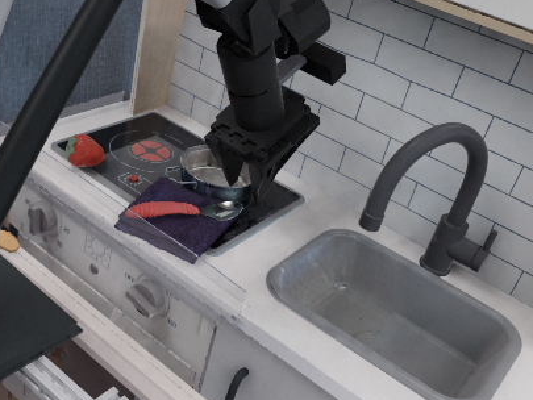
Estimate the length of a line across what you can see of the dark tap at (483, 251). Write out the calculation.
Physical span ≈ 5.0 cm
Opposite edges: (474, 270), (494, 230)
Span in pixels = sqrt((494 - 474)^2 + (270 - 230)^2) = 45 px
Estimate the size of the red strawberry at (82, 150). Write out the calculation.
Physical span ≈ 4.4 cm
Opposite edges: (66, 150), (103, 150)
Span in pixels = 103 - 66 = 37 px
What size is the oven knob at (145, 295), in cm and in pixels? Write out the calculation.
Physical span ≈ 4.1 cm
Opposite edges: (135, 284), (160, 311)
Span in pixels = sqrt((160 - 135)^2 + (311 - 284)^2) = 37 px
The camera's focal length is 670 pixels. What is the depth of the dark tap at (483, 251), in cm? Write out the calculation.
Depth = focal length * physical span / span in pixels = 670 * 5.0 / 45 = 74.4 cm
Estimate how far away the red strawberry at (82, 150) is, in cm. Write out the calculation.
Depth = focal length * physical span / span in pixels = 670 * 4.4 / 37 = 79.7 cm
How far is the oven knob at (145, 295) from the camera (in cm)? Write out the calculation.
Depth = focal length * physical span / span in pixels = 670 * 4.1 / 37 = 74.2 cm
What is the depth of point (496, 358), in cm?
68.4
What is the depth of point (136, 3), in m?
1.043
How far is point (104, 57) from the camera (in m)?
1.045
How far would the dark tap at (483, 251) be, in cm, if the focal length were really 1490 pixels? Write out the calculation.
Depth = focal length * physical span / span in pixels = 1490 * 5.0 / 45 = 165.6 cm
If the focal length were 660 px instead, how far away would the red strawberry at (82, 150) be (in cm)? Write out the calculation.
Depth = focal length * physical span / span in pixels = 660 * 4.4 / 37 = 78.5 cm
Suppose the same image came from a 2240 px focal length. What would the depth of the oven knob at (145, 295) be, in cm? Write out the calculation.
Depth = focal length * physical span / span in pixels = 2240 * 4.1 / 37 = 248.2 cm
